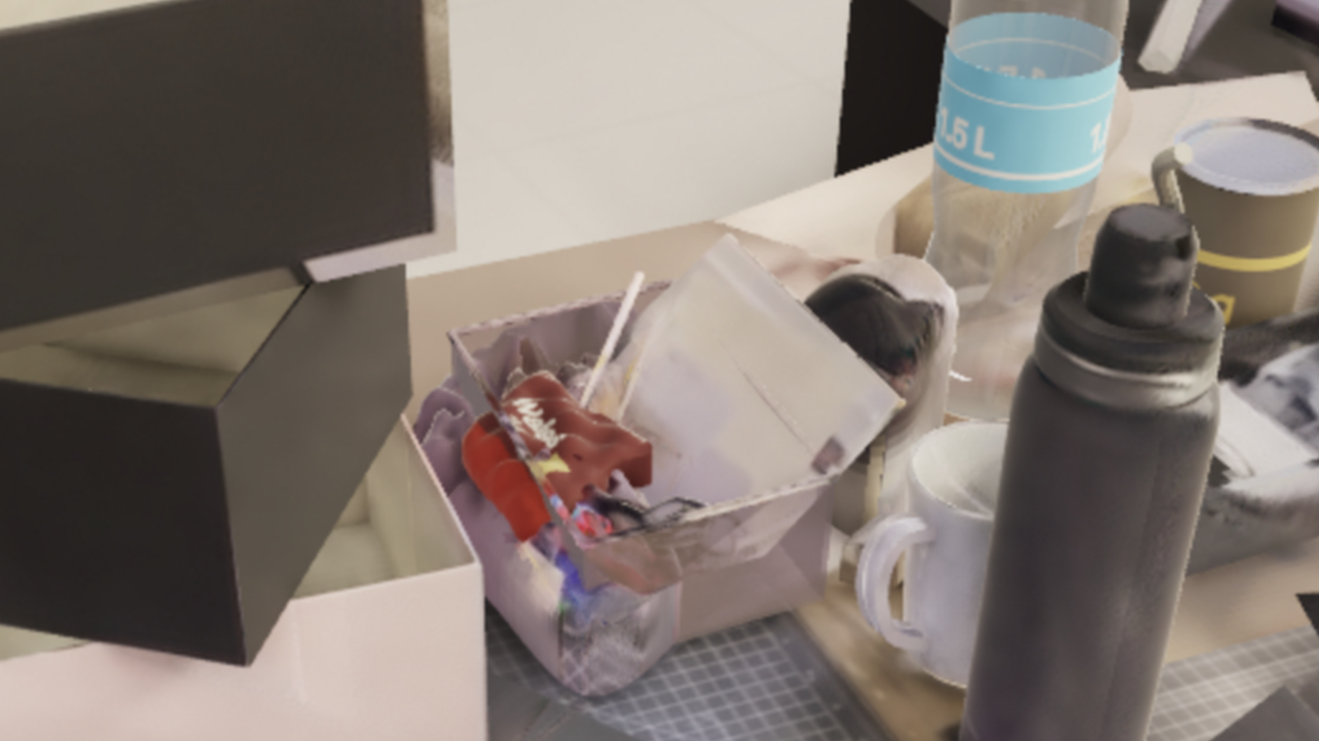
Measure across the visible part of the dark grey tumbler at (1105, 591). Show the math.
True size ≈ 7.3 cm
Opposite edges: (984, 573), (1176, 603)
Size in the image = √((1176 - 984)² + (603 - 573)²) = 194 px
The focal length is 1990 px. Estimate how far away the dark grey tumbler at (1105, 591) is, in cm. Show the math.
Distance from the camera = focal length × true size / size in the image = 1990 × 7.3 / 194 = 74.9 cm
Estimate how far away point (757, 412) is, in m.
0.966
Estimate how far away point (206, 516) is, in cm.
70.3
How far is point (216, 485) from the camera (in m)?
0.694
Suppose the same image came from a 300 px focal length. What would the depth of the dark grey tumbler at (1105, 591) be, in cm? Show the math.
Distance from the camera = focal length × true size / size in the image = 300 × 7.3 / 194 = 11.3 cm
